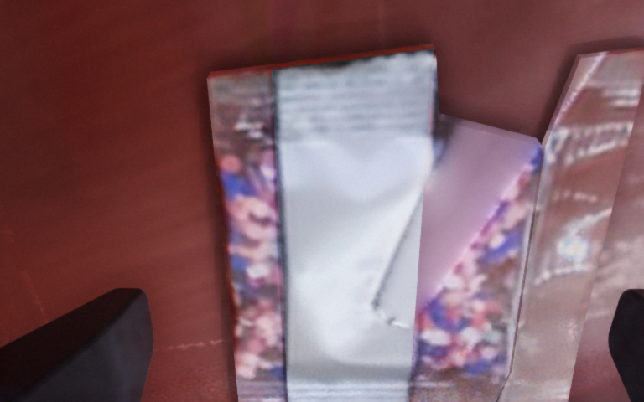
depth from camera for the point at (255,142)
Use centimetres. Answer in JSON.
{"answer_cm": 8.8}
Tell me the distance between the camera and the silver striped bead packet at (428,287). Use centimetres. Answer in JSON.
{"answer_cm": 10.1}
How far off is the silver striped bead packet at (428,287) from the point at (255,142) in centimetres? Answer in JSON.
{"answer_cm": 3.8}
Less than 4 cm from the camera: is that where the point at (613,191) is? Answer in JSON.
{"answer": false}
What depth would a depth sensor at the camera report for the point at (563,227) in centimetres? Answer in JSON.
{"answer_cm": 9.7}
